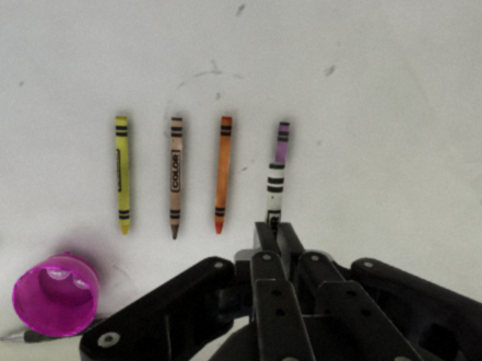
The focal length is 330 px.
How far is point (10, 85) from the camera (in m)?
0.22
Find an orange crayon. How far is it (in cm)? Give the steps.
Pixel: (225, 135)
Opposite edges: (219, 233), (226, 116)
Apparent size = √((226 - 219)² + (233 - 116)²) = 117 px
Real size ≈ 8.8 cm
Distance from the camera = focal length × real size / apparent size = 330 × 8.8 / 117 = 24.8 cm
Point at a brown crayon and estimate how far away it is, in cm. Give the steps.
Pixel: (174, 200)
Opposite edges: (175, 239), (176, 117)
Apparent size = √((176 - 175)² + (239 - 117)²) = 122 px
Real size ≈ 9.1 cm
Distance from the camera = focal length × real size / apparent size = 330 × 9.1 / 122 = 24.6 cm
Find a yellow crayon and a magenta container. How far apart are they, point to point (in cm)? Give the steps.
Yellow crayon: at (126, 217), depth ≈ 24.8 cm
Magenta container: at (46, 304), depth ≈ 26.0 cm
Difference across the image ≈ 9.6 cm
Depth difference = 26.0 - 24.8 = 1.2 cm
Distance = √(difference across the image² + depth difference²) = √(9.6² + 1.2²) = 9.7 cm
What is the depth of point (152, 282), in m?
0.28
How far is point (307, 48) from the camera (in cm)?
22.5
